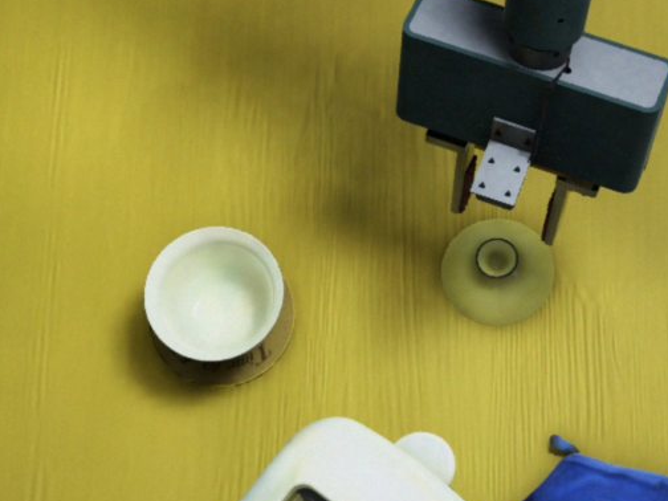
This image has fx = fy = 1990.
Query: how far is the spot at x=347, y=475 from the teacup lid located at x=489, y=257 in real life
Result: 0.24 metres
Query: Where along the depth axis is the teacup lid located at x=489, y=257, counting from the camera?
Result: 1.30 metres
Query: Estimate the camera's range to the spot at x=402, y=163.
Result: 1.35 metres
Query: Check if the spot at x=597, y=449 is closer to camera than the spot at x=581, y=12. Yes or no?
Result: no
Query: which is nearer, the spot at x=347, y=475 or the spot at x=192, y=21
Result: the spot at x=347, y=475
